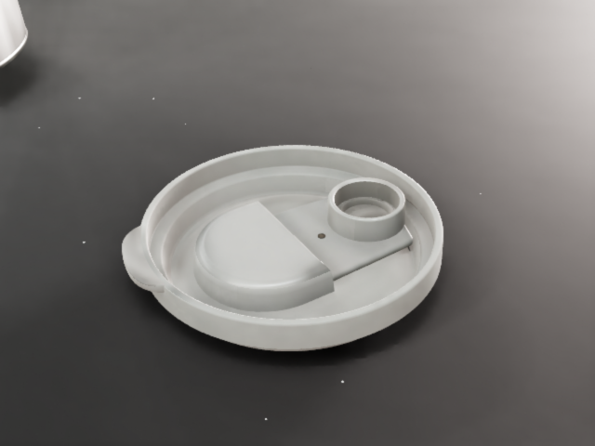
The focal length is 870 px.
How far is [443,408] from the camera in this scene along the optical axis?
21.9 cm

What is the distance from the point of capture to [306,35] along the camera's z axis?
425 mm

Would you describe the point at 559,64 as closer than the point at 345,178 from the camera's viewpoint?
No

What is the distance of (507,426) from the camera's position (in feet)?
0.705

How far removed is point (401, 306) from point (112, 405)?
0.253 ft

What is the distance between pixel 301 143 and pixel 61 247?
0.106 metres

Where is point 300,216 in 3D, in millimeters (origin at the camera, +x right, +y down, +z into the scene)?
(1, -2, 268)

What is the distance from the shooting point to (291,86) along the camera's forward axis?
375 millimetres

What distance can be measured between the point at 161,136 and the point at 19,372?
13.2 cm

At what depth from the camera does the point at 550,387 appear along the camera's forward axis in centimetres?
22.7

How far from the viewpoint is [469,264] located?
0.892ft

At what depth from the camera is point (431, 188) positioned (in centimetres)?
31.0

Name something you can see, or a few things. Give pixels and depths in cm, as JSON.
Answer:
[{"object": "flask lid", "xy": [312, 280], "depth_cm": 23.6}]

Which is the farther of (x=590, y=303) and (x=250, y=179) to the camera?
(x=250, y=179)

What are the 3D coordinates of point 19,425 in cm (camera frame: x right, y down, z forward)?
(-6.6, 4.8, 20.6)

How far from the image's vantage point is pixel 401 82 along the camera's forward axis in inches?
15.18

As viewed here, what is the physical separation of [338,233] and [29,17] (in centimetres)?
24.2

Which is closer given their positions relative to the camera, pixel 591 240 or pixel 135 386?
pixel 135 386
